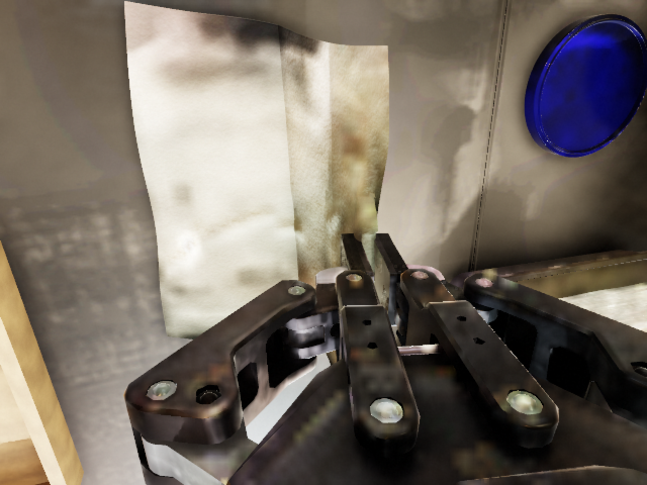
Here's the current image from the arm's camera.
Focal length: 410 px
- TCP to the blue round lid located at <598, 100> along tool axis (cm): 11.9
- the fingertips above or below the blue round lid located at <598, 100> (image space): below
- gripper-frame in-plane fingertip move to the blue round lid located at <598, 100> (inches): right 6.9 and up 2.0
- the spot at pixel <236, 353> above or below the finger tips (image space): below
